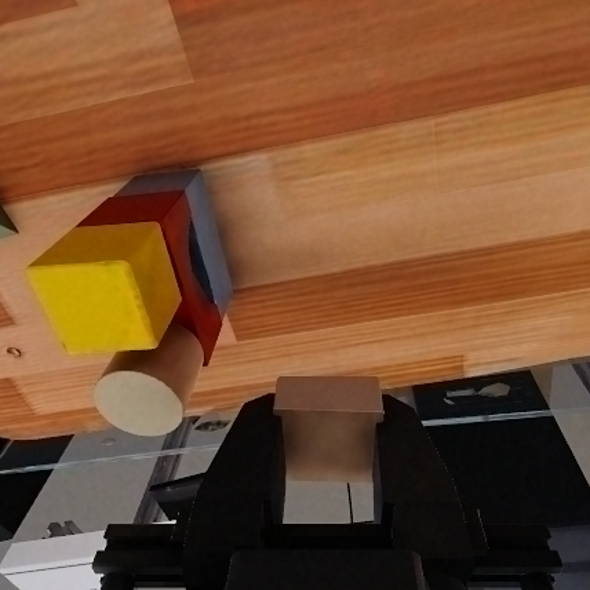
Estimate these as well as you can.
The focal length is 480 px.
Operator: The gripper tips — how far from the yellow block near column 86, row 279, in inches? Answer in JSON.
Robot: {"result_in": 3.1}
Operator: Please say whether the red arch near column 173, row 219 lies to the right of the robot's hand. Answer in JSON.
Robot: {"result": false}
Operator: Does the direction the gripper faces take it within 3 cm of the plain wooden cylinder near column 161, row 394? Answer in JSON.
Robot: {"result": false}
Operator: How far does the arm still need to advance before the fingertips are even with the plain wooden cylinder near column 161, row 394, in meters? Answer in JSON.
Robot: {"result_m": 0.011}
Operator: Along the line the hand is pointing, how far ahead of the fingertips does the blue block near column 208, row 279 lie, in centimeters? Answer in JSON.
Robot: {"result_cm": 7.1}
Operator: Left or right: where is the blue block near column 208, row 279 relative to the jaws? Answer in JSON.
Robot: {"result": "left"}
